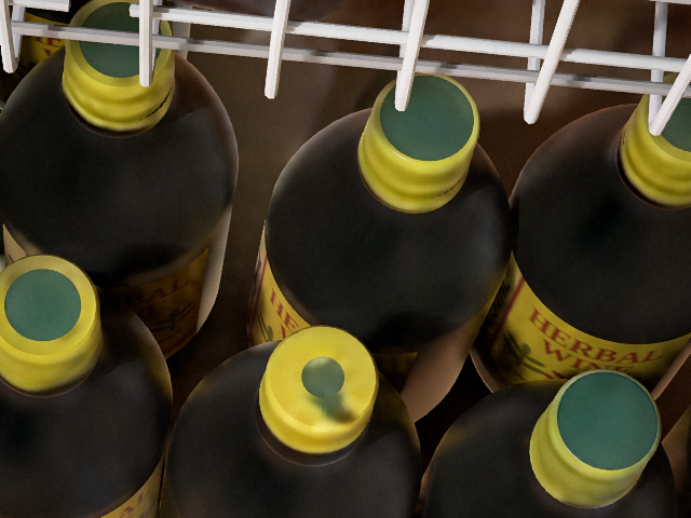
distance from camera to point <680, 476> (m): 0.731
depth difference (point <353, 357> farther than the white wire basket at <11, 46>) (m): 0.137
closest between point <281, 245> and point <364, 36>: point <364, 36>
point <437, 372> depth value (m): 0.767
point <129, 246> depth (from camera) (m): 0.715
